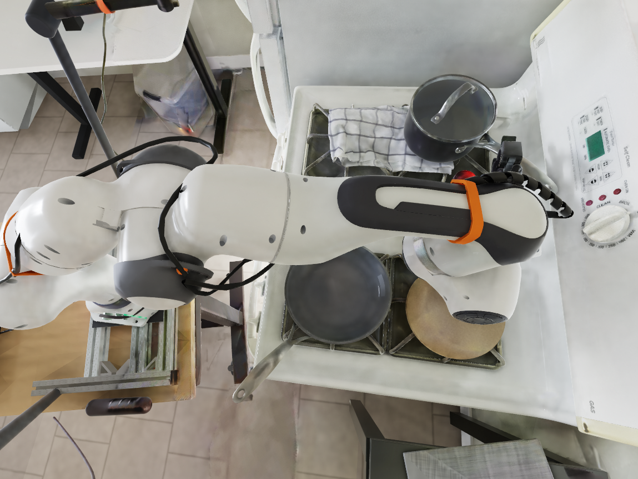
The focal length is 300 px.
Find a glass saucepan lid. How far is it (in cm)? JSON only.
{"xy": [452, 118], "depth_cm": 60.0}
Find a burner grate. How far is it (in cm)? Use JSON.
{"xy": [315, 104], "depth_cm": 76.9}
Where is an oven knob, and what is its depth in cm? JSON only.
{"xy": [612, 219], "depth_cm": 42.3}
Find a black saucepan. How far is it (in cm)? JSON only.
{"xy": [433, 146], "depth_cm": 62.7}
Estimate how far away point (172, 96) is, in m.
1.62
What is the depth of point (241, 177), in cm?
31.1
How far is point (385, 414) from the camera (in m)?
1.40
